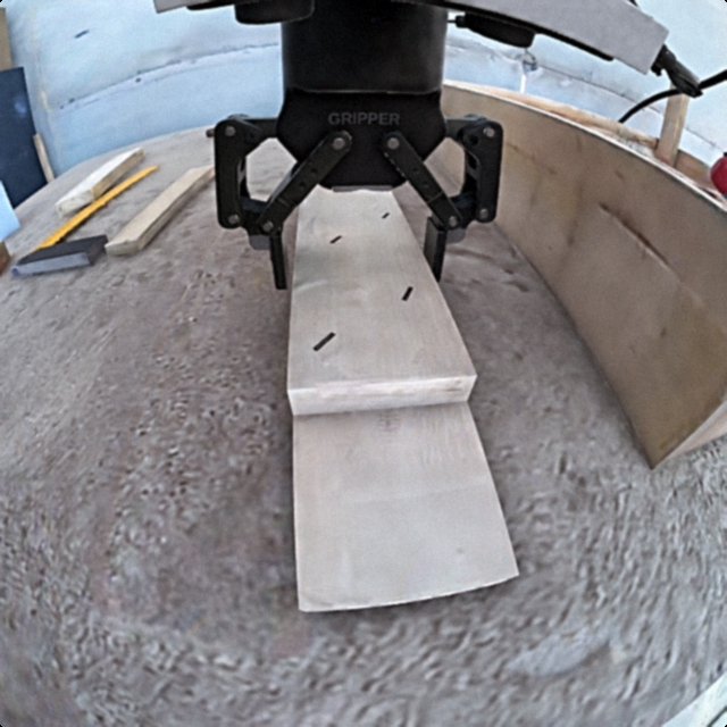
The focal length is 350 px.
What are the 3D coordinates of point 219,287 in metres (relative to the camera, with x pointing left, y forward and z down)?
(0.104, 0.236, -0.054)

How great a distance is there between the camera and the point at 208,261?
26.1 centimetres

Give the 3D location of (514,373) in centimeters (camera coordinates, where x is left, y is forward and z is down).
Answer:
(-8.6, 18.9, 0.5)

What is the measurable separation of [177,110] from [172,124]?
0.162 ft

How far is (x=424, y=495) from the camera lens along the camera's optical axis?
0.12m

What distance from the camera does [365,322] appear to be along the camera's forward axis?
0.518 ft

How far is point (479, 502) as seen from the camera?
11.9 centimetres

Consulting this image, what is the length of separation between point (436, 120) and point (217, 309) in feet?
0.57

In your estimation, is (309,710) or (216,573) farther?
(216,573)

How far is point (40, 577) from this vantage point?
9.6 centimetres

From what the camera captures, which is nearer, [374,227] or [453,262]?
[374,227]

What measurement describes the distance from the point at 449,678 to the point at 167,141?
3.563 feet

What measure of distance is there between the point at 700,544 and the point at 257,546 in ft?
0.75

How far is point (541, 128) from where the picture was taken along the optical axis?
0.20 metres

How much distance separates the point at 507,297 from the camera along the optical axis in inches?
9.23

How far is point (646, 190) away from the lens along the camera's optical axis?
0.419 ft

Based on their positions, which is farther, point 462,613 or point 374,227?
point 374,227

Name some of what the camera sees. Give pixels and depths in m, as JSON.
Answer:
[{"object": "narrow pale wooden strip", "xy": [139, 235], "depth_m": 0.276}, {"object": "pale wooden board", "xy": [90, 184], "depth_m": 0.409}]
